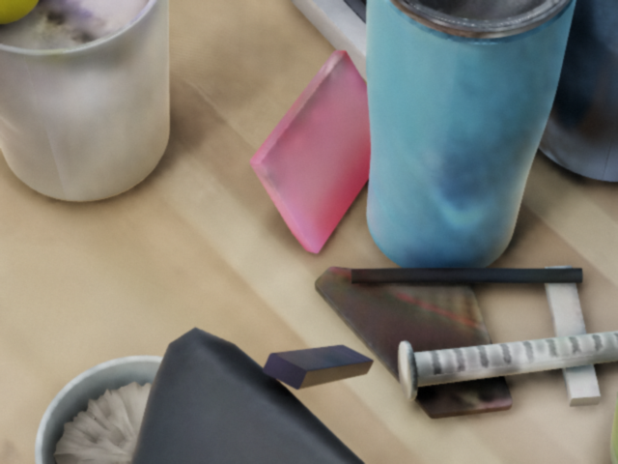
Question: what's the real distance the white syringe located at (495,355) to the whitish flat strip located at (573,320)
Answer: ~5.1 cm

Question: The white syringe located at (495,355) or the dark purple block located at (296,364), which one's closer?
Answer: The closer one is the dark purple block.

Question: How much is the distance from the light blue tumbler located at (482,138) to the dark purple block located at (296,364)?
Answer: Roughly 17.1 cm.

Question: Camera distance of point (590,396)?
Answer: About 70.6 cm from the camera.

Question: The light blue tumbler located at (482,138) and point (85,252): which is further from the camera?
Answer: The farther one is point (85,252).

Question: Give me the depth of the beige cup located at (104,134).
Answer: 72.8 cm or so.

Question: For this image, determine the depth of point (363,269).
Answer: Maybe 74.0 cm.

